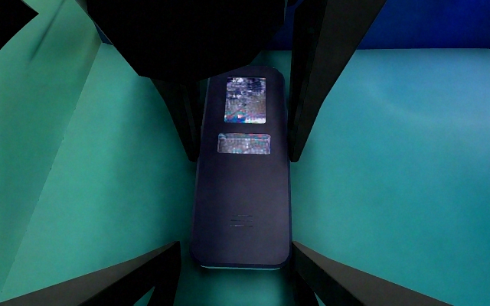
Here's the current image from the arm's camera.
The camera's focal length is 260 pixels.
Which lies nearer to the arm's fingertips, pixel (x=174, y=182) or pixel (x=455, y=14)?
pixel (x=174, y=182)
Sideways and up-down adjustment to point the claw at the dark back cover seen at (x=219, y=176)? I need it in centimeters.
left by 0.8 cm and up by 3.3 cm
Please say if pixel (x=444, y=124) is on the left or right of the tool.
right
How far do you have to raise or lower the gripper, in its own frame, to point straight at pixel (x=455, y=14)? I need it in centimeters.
up by 12.6 cm
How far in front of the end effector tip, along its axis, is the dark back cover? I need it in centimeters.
1.5 cm
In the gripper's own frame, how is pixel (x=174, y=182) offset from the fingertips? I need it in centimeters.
left by 3.6 cm, up by 2.4 cm and forward by 3.2 cm
